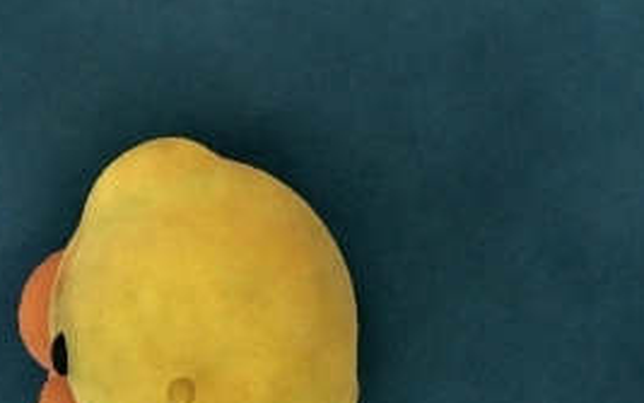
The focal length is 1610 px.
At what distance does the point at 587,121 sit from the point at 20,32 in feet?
0.20

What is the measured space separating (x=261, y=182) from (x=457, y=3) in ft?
0.09

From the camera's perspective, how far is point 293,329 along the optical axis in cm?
14.7

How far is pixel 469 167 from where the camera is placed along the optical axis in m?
0.17

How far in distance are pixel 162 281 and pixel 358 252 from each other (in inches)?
1.29

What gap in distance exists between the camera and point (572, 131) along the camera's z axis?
0.17m

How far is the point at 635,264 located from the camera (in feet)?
0.58

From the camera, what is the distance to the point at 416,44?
6.56 inches

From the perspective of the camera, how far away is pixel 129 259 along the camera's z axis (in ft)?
0.48

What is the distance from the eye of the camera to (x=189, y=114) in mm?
166

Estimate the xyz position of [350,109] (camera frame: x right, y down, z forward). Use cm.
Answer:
(0.3, -1.0, 16.8)

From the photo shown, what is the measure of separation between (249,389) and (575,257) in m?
0.05

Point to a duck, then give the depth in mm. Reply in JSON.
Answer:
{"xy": [177, 377], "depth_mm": 144}

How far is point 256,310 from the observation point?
0.477ft

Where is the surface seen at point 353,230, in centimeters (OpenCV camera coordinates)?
(0.3, 0.3, 17.2)
